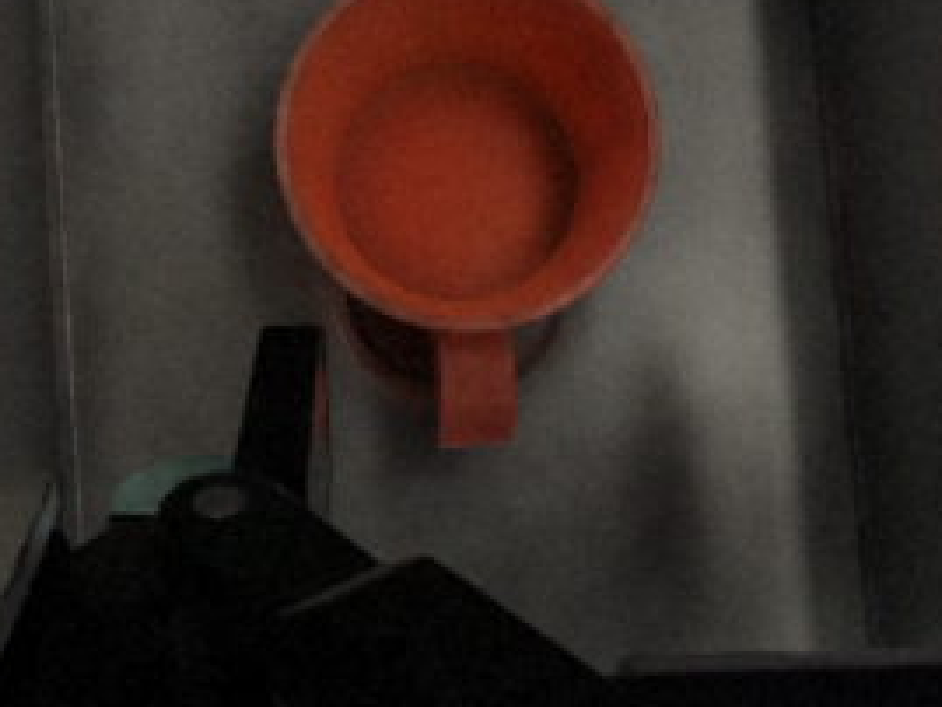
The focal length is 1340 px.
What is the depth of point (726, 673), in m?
0.096
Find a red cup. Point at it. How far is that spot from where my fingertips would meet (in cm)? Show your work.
Where the fingertips would meet: at (640, 333), depth ≈ 17.0 cm
Red cup: at (449, 78), depth ≈ 24.0 cm
Forward = object depth - fingertip depth = 24.0 - 17.0 = 7.0 cm
Right of the fingertips ≈ -2.2 cm
Down from the fingertips ≈ -4.6 cm
Straight-line distance = √(forward² + right² + down²) = √(7.0² + (-2.2)² + (-4.6)²) = 8.7 cm
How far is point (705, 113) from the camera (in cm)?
24.3
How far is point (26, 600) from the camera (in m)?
0.106
